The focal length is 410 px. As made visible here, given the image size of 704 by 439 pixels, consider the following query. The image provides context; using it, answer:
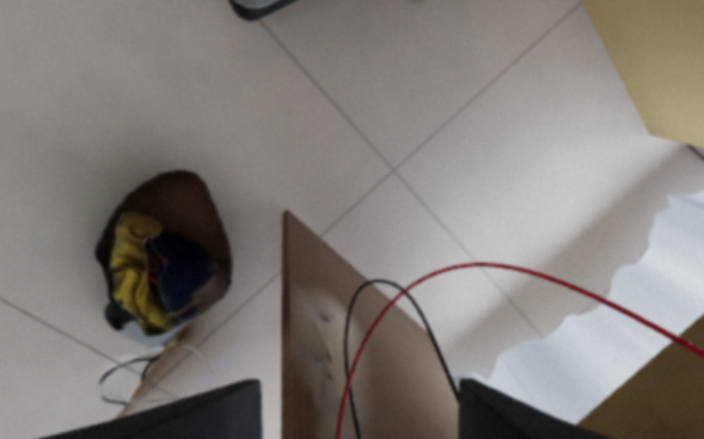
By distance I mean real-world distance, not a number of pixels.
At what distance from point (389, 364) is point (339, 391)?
0.201m

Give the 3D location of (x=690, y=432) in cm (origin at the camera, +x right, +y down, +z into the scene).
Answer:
(44.8, 27.9, 50.5)

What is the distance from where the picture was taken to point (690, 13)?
574 millimetres

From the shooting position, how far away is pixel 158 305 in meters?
0.815

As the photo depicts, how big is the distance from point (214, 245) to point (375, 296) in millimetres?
340

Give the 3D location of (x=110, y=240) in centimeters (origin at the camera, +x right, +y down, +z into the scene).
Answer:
(-40.3, 3.2, 75.7)

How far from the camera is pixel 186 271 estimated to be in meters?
0.768

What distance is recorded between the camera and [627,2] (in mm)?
667

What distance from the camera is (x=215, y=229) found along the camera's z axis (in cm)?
78.1

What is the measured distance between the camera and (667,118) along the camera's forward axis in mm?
809

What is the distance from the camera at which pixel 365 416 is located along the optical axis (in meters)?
0.484

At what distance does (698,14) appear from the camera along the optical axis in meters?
0.564

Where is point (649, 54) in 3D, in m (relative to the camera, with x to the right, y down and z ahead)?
(0.581, -0.322, 0.717)

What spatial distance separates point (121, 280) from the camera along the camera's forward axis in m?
0.756

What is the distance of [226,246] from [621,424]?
0.711m

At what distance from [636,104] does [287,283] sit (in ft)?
2.865
